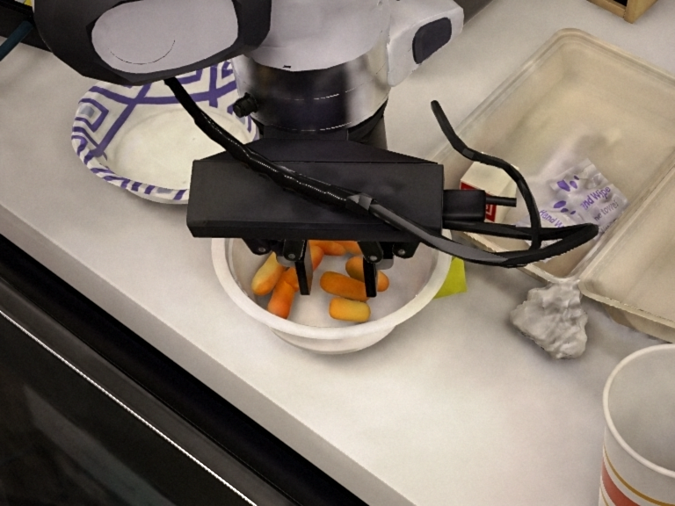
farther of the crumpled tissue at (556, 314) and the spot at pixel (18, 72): spot at pixel (18, 72)
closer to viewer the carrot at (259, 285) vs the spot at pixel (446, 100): carrot at (259, 285)
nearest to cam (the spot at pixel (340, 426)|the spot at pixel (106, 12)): spot at pixel (106, 12)
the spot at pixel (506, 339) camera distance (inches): 35
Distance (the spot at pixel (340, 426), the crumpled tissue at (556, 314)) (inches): 6
